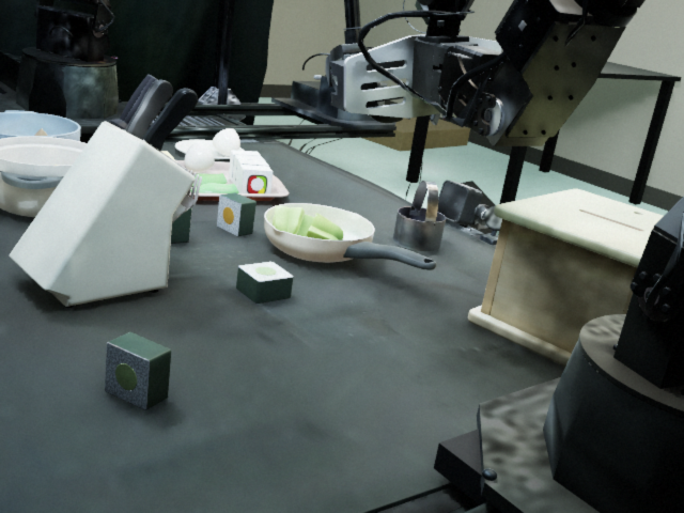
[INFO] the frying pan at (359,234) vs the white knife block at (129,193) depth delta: 24 cm
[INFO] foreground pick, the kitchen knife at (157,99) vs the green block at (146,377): the green block
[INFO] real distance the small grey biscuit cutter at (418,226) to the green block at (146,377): 43 cm
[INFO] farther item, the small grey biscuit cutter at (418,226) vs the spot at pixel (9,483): the small grey biscuit cutter at (418,226)
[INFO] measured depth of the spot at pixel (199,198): 93 cm
